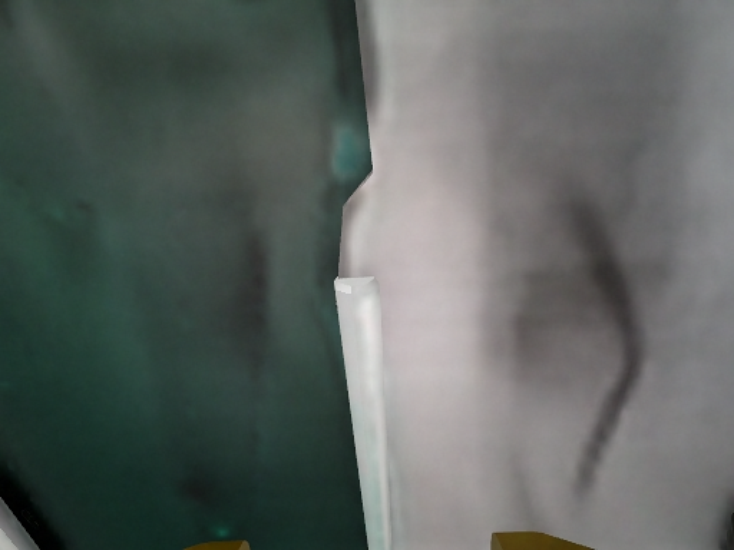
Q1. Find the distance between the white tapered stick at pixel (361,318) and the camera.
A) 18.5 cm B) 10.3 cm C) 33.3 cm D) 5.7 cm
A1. B

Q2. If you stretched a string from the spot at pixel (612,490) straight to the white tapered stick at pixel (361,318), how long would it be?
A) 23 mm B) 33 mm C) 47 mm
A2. C

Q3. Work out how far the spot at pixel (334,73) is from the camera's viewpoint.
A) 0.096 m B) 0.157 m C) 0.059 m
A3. A

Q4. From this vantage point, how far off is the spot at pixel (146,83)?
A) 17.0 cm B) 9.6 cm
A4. B

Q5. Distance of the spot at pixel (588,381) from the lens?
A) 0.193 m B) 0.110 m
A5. B

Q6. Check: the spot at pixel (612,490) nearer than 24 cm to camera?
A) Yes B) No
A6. A

